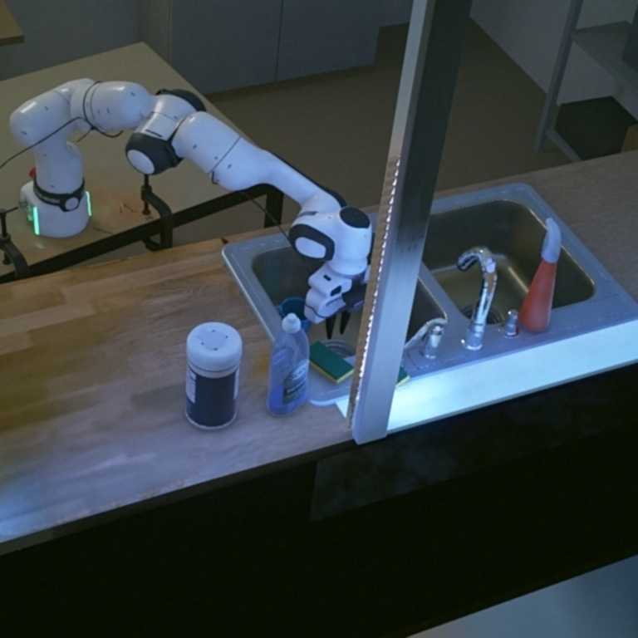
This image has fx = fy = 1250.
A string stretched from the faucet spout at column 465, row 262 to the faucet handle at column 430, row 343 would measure 0.19 m.
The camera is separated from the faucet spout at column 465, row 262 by 2.69 m.
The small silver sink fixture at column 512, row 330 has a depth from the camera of 2.77 m.
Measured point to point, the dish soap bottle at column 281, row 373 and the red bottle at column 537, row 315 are 0.65 m apart.
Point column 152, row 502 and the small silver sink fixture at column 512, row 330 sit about 0.91 m from each other.
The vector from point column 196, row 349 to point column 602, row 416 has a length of 1.12 m.
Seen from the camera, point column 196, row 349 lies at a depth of 2.38 m.
